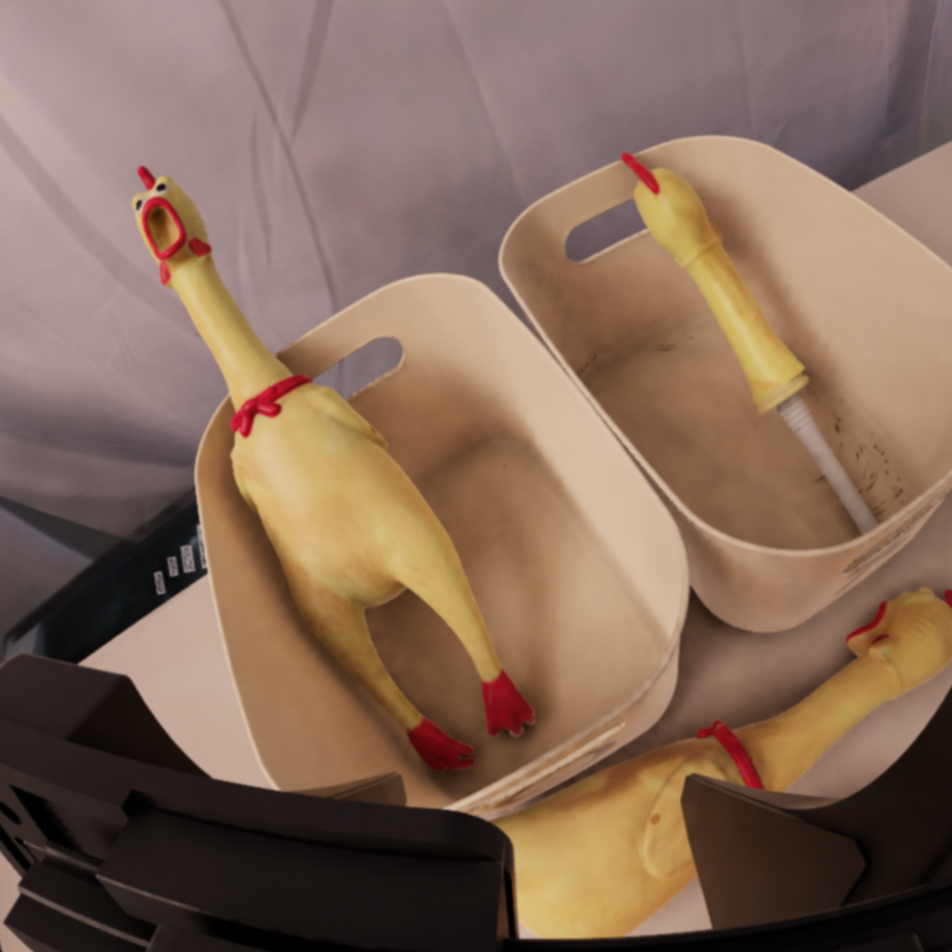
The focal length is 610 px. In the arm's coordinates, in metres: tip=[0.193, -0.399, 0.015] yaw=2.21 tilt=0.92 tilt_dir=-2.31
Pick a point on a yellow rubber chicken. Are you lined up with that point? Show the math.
Yellow rubber chicken: pixel (311, 510)
Spot straight below the gripper: (601, 794)
Error right in the image ≈ -0.125 m
Error up in the image ≈ 0.120 m
Image right, in the arm's axes = (cos(yaw), sin(yaw)) = (cos(2.21), sin(2.21)) = (-0.597, 0.803)
Image up, in the arm's axes = (-sin(yaw), cos(yaw)) = (-0.803, -0.597)
Move = error right × image right + error up × image up = -0.125 × (-0.597, 0.803) + 0.120 × (-0.803, -0.597) = (-0.022, -0.172) m
Target = tip + move = (0.193, -0.399) + (-0.022, -0.172) = (0.171, -0.571) m
Length of the move = √((-0.022)² + (-0.172)²) = 0.173 m
Lined up (within 0.02 m)? 0.173 ≥ 0.02, so no
